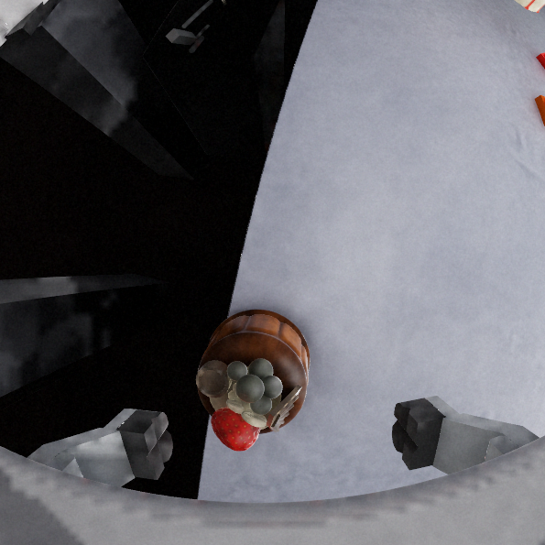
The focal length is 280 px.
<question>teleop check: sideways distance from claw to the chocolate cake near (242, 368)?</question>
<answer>Left: 1.4 cm</answer>
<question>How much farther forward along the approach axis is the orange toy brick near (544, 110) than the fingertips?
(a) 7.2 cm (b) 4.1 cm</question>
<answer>(a)</answer>
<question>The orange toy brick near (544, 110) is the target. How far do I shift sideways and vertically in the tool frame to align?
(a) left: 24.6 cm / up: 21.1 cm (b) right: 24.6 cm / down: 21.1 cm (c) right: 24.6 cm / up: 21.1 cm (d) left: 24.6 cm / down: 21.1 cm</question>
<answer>(c)</answer>
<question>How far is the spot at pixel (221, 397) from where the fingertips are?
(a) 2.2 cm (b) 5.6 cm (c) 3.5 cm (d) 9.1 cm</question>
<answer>(c)</answer>
